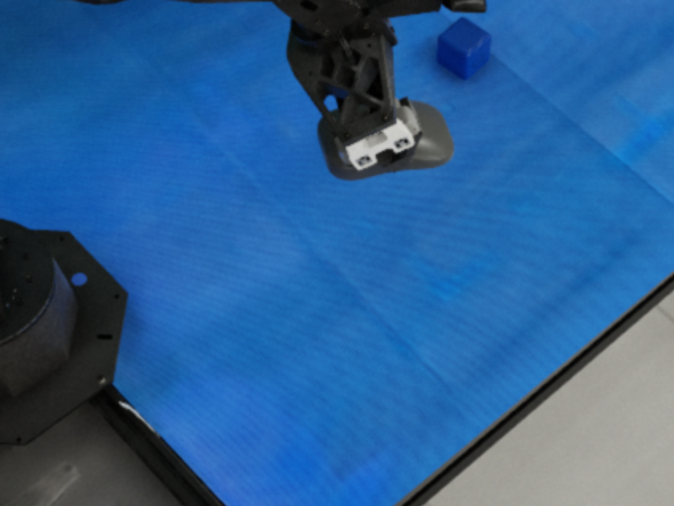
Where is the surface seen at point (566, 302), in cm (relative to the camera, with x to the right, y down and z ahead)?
(20.8, 4.4, 116.0)

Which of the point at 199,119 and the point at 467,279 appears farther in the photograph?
the point at 199,119

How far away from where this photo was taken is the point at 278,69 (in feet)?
4.315

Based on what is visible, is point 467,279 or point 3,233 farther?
point 467,279

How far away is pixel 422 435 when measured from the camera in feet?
3.573

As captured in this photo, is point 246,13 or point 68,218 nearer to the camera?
point 68,218

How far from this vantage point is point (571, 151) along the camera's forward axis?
1.255m

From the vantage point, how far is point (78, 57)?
132.4 centimetres

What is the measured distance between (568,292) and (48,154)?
1.666 feet

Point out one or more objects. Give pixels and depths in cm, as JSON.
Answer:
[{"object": "blue block", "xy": [459, 57], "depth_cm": 128.1}]

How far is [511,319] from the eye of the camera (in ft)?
3.775

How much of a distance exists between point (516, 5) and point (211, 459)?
0.593m

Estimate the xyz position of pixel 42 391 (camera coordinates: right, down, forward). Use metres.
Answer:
(-0.238, 0.112, 1.068)

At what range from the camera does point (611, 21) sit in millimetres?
1349

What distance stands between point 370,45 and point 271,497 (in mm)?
384

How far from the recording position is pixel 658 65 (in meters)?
1.315

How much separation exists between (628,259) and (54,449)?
0.536 meters

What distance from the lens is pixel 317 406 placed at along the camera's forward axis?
3.627 ft
